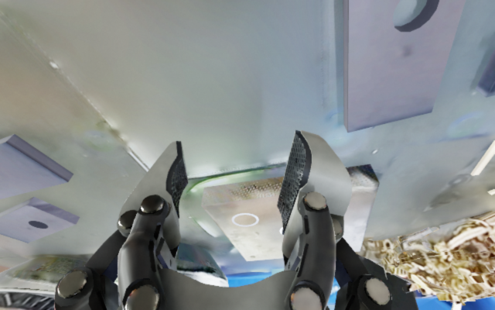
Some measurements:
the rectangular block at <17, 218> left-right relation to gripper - left
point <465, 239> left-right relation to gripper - right
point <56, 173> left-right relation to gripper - left
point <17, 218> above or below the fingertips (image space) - below
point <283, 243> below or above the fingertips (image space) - below
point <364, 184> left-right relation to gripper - right
